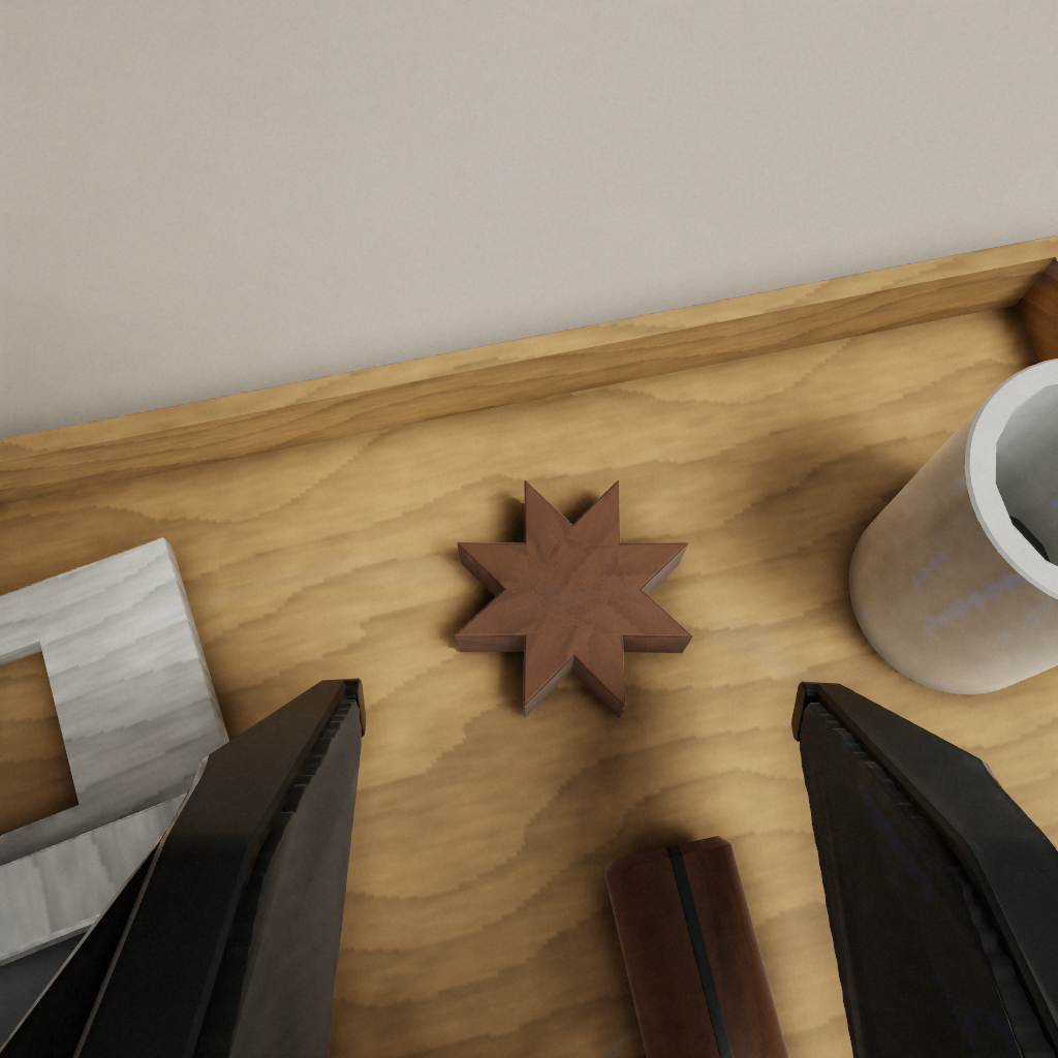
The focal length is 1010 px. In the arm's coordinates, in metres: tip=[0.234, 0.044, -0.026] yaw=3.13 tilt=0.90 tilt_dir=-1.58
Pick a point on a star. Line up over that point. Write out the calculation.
Star: pixel (569, 622)
Going straight down, the gripper lands at: (569, 733)
Error right in the image ≈ 0.000 m
Error up in the image ≈ 0.011 m
Image right, in the arm's axes = (cos(yaw), sin(yaw)) = (cos(3.13), sin(3.13)) = (-1.000, 0.012)
Image up, in the arm's axes = (-sin(yaw), cos(yaw)) = (-0.012, -1.000)
Move = error right × image right + error up × image up = 0.000 × (-1.000, 0.012) + 0.011 × (-0.012, -1.000) = (0.000, -0.011) m
New position = tip + move = (0.234, 0.044) + (0.000, -0.011) = (0.234, 0.033) m
Length of the move = √(0.000² + (-0.011)²) = 0.011 m
Lined up to begin with (within 0.02 m)? 0.011 < 0.02, so yes
